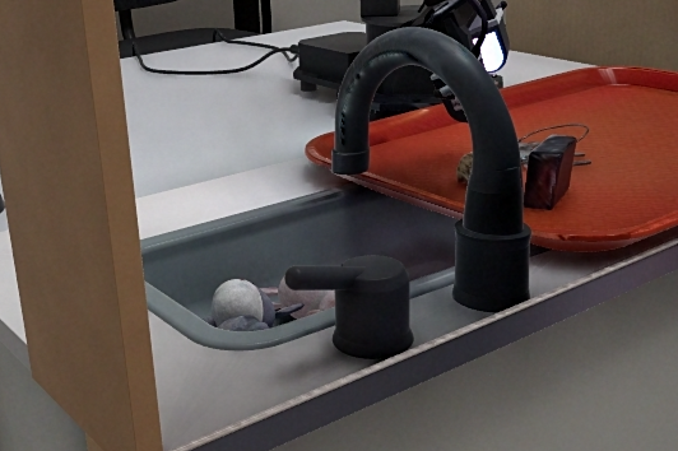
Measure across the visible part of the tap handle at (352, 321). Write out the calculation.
True span ≈ 4.9 cm
Edges: (344, 261), (357, 357)
Span in the image = √((357 - 344)² + (357 - 261)²) = 97 px
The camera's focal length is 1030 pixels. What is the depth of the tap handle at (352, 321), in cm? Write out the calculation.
Distance = focal length × true span / span in the image = 1030 × 4.9 / 97 = 52.0 cm
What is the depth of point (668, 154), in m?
0.78
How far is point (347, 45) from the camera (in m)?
1.04
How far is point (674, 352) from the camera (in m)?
0.70
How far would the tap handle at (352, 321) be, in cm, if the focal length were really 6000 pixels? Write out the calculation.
Distance = focal length × true span / span in the image = 6000 × 4.9 / 97 = 303.1 cm
